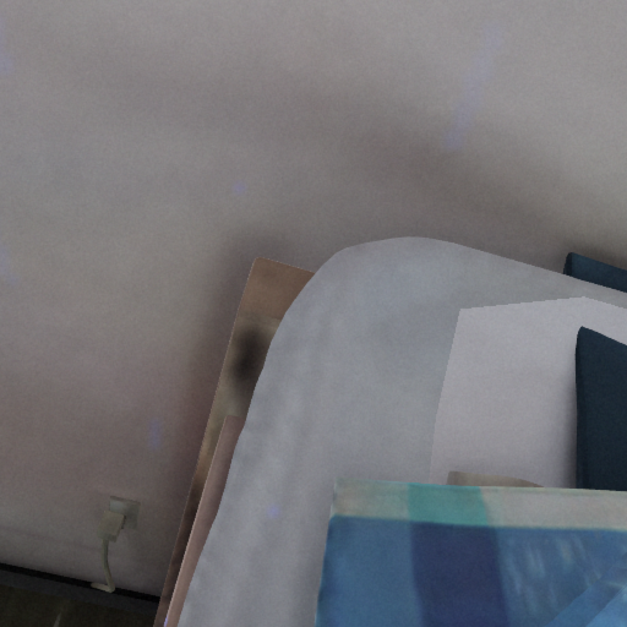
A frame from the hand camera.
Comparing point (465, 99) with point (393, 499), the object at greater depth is point (465, 99).
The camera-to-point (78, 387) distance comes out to 65 centimeters.
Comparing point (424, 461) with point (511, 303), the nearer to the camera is point (424, 461).
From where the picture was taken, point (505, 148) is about 39 centimeters away.
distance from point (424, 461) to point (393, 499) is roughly 9 centimeters
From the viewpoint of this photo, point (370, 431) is 29 centimeters away.
